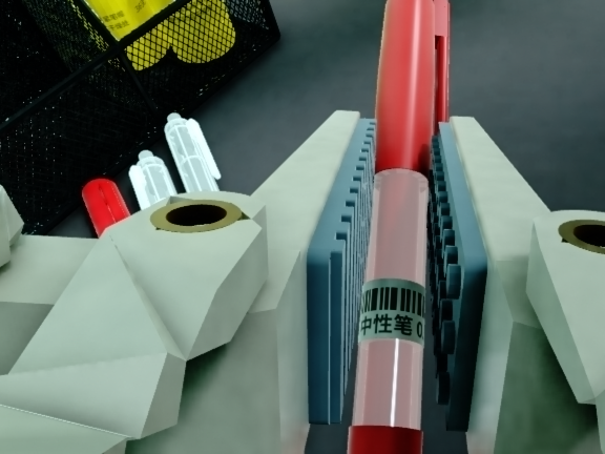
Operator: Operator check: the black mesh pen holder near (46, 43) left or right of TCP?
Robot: For the black mesh pen holder near (46, 43), it's left.
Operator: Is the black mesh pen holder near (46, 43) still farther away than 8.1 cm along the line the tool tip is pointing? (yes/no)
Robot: yes
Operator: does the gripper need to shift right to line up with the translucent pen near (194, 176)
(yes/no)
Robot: no
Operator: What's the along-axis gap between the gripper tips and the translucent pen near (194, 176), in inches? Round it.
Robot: Approx. 4 in.
